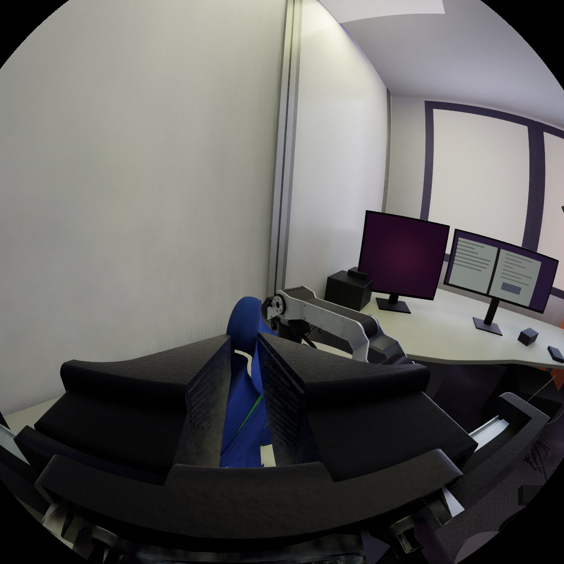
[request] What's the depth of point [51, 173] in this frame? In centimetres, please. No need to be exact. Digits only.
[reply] 36
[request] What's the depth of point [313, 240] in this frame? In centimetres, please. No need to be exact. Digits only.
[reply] 122
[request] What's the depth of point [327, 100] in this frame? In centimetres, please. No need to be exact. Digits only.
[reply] 98
